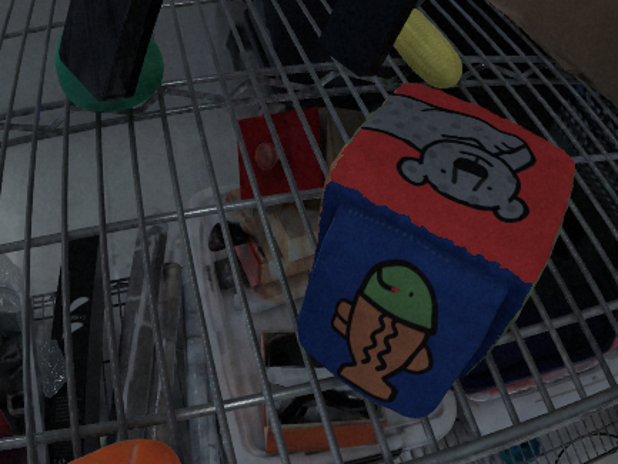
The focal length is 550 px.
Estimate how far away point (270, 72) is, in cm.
34.7
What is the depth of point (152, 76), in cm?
28.8
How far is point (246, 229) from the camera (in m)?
0.684
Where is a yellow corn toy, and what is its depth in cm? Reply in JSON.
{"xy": [428, 59], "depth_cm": 32.5}
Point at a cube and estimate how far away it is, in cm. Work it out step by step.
Pixel: (416, 236)
Edges: (321, 200), (525, 302)
Size in pixels = √((525 − 321)² + (302 − 200)²) = 228 px
True size ≈ 7.7 cm
Depth = focal length × true size ÷ size in pixels = 550 × 7.7 ÷ 228 = 18.6 cm
